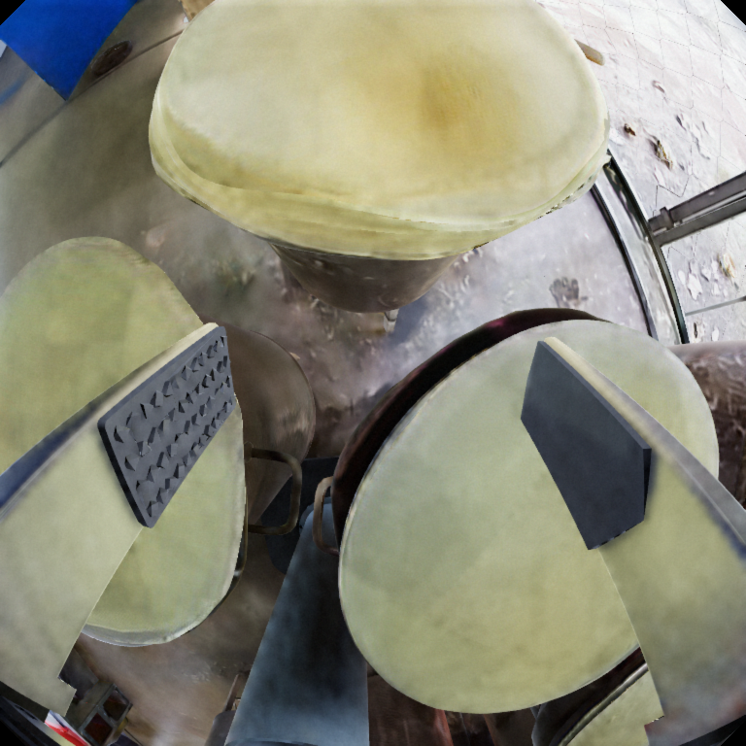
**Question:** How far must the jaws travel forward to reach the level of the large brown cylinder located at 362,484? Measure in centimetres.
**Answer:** 9.6cm from the fingertips.

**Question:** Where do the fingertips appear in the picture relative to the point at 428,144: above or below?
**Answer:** The fingertips appear below the point at 428,144 in the picture.

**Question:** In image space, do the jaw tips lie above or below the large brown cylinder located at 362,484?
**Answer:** In the picture, the jaw tips are above the large brown cylinder located at 362,484.

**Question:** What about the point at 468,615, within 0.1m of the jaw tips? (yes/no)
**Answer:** no

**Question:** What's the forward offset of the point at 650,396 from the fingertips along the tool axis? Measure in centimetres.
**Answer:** Roughly 12.4cm ahead of the tips.

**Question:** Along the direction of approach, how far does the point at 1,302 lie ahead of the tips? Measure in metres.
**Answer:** 0.134m ahead.

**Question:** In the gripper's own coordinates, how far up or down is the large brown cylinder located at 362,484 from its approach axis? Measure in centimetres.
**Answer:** Move the gripper 12.8cm down.

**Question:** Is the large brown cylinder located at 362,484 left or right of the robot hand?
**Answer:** Should be left.

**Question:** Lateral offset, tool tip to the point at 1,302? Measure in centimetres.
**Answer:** 41.9cm to the left, more or less.

